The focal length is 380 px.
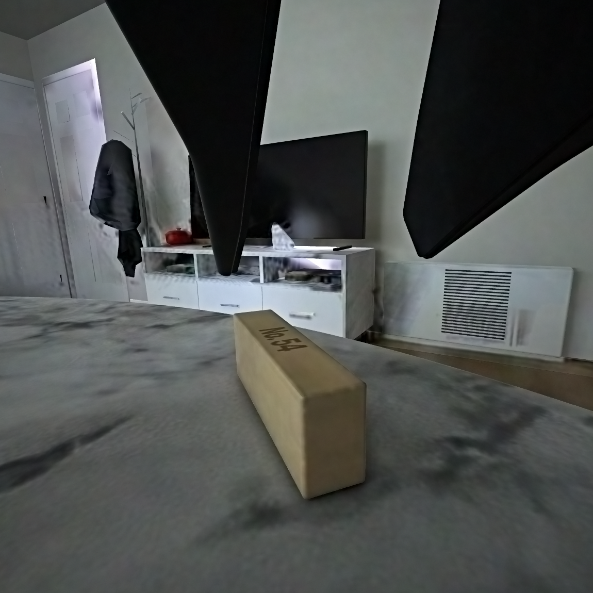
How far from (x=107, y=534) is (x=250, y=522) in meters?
0.03

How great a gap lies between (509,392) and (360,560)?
88 mm

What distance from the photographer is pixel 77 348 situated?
186 mm

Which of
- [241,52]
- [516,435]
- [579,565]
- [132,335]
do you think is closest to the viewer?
[241,52]

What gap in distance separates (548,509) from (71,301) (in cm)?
31.9

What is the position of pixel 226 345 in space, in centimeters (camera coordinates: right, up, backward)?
(-3.4, -2.4, -18.3)

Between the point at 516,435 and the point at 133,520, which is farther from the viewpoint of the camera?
the point at 516,435

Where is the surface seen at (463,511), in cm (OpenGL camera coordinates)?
(3.5, -4.5, -7.6)

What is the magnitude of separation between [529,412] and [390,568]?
0.246 feet

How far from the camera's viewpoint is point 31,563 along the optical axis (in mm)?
68

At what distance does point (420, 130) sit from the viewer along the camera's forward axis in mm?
75

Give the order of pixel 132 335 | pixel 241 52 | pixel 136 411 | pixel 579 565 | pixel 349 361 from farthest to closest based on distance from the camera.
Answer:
1. pixel 132 335
2. pixel 349 361
3. pixel 136 411
4. pixel 579 565
5. pixel 241 52

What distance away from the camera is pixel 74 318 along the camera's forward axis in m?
0.24

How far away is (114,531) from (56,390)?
3.34 inches

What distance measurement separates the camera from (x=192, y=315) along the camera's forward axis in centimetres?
24.2

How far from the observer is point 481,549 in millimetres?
67

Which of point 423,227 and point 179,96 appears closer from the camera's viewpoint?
point 179,96

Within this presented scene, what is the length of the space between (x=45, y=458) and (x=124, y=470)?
0.02 m

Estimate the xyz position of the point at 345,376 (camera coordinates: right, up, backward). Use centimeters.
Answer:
(1.1, -1.8, -8.3)

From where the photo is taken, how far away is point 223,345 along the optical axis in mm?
184

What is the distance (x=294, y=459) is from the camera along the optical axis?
84 mm

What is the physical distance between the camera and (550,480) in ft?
0.28

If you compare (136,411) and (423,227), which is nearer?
(423,227)
